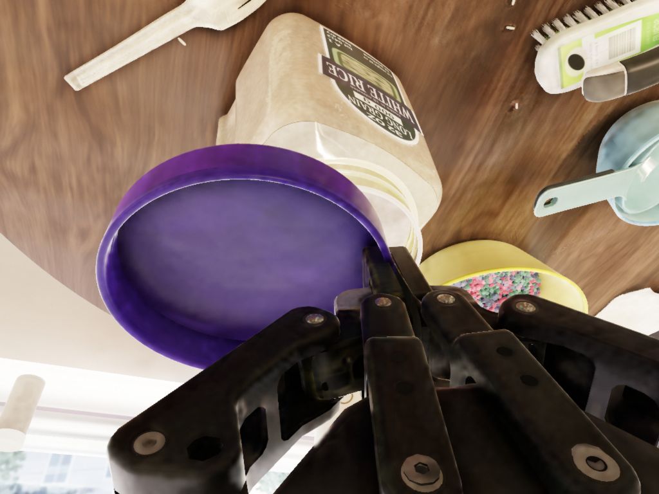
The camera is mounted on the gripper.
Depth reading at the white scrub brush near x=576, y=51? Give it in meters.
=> 0.296 meters
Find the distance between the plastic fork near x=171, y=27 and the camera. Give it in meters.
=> 0.290 meters
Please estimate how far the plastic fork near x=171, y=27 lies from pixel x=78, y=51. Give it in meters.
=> 0.060 meters
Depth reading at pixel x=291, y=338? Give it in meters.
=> 0.112 meters
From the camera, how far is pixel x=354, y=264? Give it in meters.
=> 0.175 meters
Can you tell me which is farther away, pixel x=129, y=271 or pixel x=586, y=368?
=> pixel x=129, y=271
